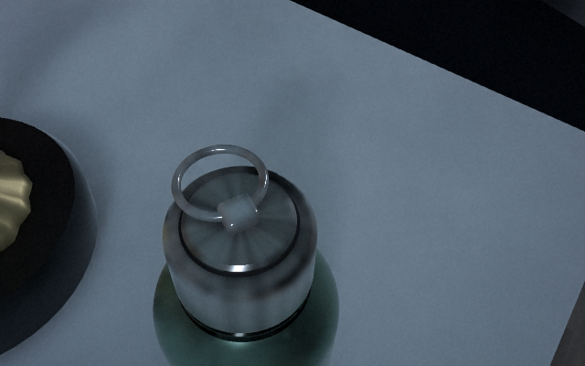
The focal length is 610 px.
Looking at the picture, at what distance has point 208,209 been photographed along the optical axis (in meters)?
0.169

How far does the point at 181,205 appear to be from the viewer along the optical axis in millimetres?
167

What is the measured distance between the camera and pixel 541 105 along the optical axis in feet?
2.397

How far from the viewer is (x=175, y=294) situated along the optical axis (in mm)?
195

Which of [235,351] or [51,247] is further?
[51,247]

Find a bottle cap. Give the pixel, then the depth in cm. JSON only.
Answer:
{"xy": [261, 266], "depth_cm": 16.1}

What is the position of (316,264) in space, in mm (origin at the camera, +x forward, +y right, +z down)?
(205, 8, 28)

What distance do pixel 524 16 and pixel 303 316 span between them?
754mm

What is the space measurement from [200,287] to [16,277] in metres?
0.147

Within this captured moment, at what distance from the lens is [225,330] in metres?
0.179

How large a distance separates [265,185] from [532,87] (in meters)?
0.662

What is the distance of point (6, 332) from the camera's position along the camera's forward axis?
0.272 m

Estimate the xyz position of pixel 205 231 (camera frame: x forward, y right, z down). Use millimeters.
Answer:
(165, -24, 13)

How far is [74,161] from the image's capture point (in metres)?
0.313

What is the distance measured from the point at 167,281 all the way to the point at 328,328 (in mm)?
55

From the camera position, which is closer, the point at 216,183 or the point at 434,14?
the point at 216,183

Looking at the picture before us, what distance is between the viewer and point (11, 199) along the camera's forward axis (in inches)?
11.22

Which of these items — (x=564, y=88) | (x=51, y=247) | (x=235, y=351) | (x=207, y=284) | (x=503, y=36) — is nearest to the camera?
(x=207, y=284)
